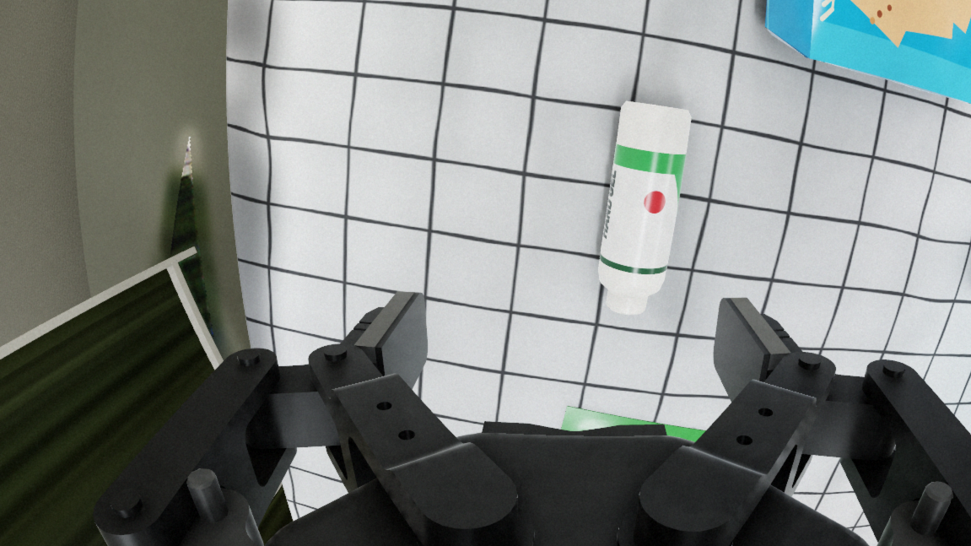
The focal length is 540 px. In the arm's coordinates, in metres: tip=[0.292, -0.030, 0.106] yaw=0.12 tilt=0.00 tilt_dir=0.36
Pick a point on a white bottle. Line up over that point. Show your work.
White bottle: at (659, 156)
Where the gripper would land: (569, 219)
Gap right in the image ≈ 0.039 m
Gap up in the image ≈ 0.037 m
Image right, in the arm's axes = (cos(yaw), sin(yaw)) = (cos(0.12), sin(0.12)) = (0.993, 0.120)
Image up, in the arm's axes = (-sin(yaw), cos(yaw)) = (-0.120, 0.993)
Move = gap right · image right + gap up · image up = 0.039 · (0.993, 0.120) + 0.037 · (-0.120, 0.993) = (0.034, 0.041) m
New position = tip + move = (0.292, -0.030) + (0.034, 0.041) = (0.326, 0.011) m
Distance to move = √(0.034² + 0.041²) = 0.053 m
Lined up before the move (within 0.02 m)? 0.053 ≥ 0.02, so no
